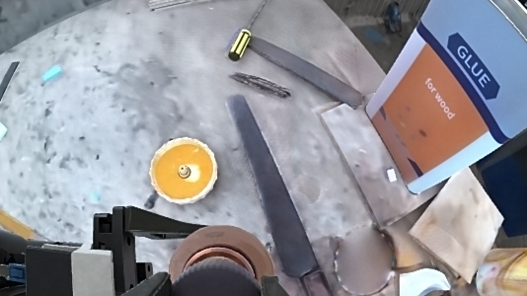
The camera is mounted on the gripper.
Sideways distance, fingertips to the large glue tin at (444, 120)? Tell me briefly.
Answer: Estimate: 25.2 cm right.
Report the depth value at the board at (375, 189). Tell me briefly.
Answer: About 36.9 cm from the camera.
right of the claw: the yellow cylindrical container at (494, 276)? Write 1 for yes and 0 for no.
Answer: 1
Distance from the jaw tips to the flat grey bar at (325, 78) along the approach axis? Tell me briefly.
Answer: Around 40.9 cm to go.
The flat grey bar at (325, 78), relative to the gripper: left side or right side? Answer in a sentence.
Answer: I'd say right.
